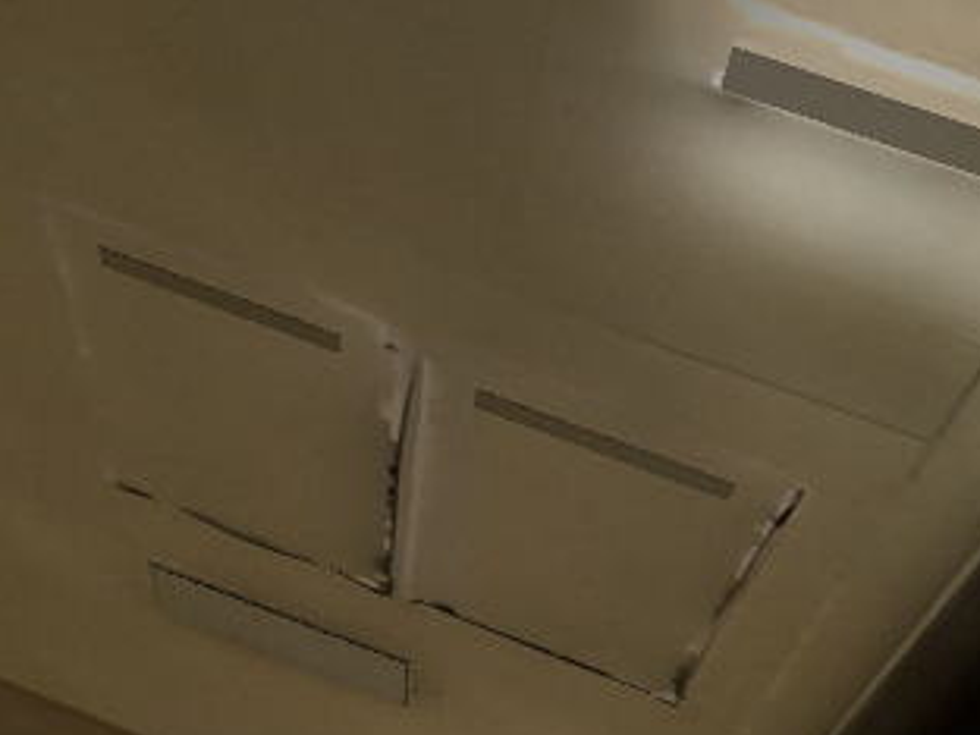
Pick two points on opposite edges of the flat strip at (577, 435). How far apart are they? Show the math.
True span ≈ 14.5 cm
Endpoints: (474, 397), (731, 492)
Apparent span = sqrt((731 - 474)^2 + (492 - 397)^2) = 274 px
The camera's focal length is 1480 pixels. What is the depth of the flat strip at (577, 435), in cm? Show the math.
Depth = focal length * true span / apparent span = 1480 * 14.5 / 274 = 78.3 cm
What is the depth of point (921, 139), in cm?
54.2
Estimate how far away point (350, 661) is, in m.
1.140
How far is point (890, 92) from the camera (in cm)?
53.4
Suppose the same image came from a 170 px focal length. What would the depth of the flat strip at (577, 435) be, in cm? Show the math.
Depth = focal length * true span / apparent span = 170 * 14.5 / 274 = 9.0 cm
